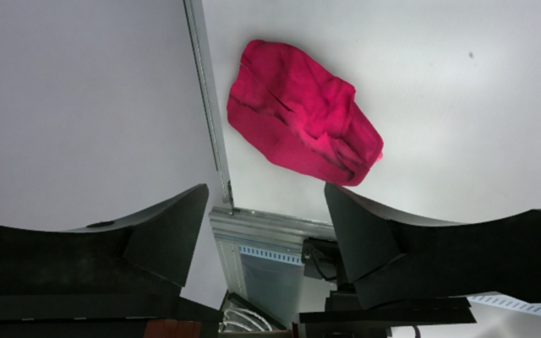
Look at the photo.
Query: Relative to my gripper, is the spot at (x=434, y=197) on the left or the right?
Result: right
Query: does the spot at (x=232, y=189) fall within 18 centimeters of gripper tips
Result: no
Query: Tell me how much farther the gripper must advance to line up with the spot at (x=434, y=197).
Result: approx. 6 centimeters
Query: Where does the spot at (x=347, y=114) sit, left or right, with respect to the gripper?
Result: right
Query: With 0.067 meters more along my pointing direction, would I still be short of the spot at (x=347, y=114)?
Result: yes
